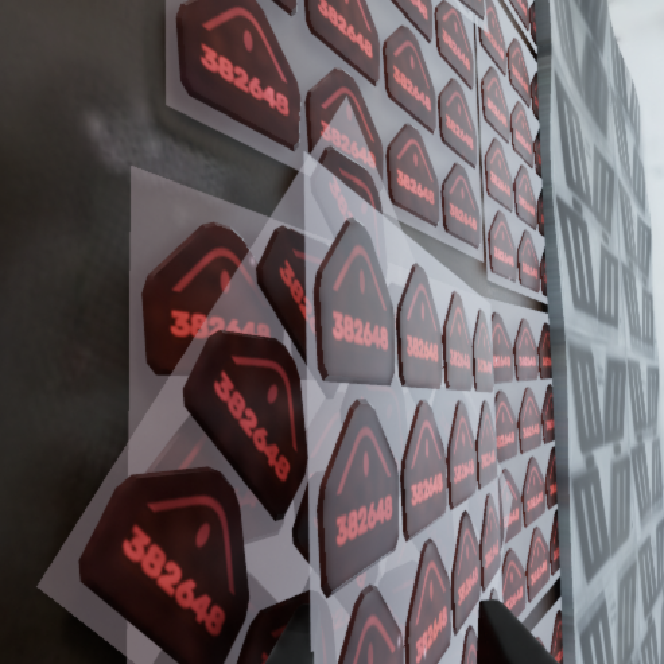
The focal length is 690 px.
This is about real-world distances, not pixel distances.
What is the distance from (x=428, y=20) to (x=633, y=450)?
385 mm

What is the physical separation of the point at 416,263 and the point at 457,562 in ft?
0.244

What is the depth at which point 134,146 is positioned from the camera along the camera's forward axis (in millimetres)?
107

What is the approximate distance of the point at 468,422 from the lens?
19.1 centimetres

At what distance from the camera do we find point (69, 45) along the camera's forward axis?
0.320 ft

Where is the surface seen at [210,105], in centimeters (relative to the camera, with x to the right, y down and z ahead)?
(-2.1, -3.9, 12.1)

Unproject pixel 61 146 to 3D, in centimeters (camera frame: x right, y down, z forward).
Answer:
(-3.7, -2.6, 9.5)

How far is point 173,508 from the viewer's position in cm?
10.3

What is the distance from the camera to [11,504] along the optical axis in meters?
0.085

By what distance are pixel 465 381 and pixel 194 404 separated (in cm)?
10.1

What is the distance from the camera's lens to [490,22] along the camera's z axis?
279 millimetres

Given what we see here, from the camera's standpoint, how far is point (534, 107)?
1.100 feet

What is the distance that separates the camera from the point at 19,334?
0.088m
